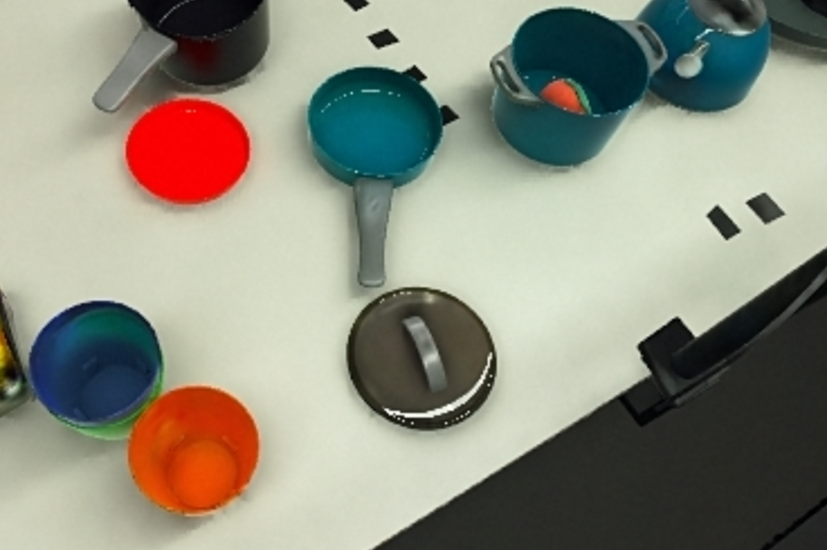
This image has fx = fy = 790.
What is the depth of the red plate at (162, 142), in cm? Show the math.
Real span ≈ 10.0 cm
Edge pixels: (126, 151), (248, 151)
Span in the image = 248 - 126 = 122 px
Depth = focal length * real span / span in the image = 790 * 10.0 / 122 = 64.8 cm
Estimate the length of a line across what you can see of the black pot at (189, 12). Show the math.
Real span ≈ 11.7 cm
Edge pixels: (128, 1), (269, 37)
Span in the image = sqrt((269 - 128)^2 + (37 - 1)^2) = 146 px
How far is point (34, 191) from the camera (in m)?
0.634
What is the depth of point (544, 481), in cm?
134.1
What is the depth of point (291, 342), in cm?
59.6
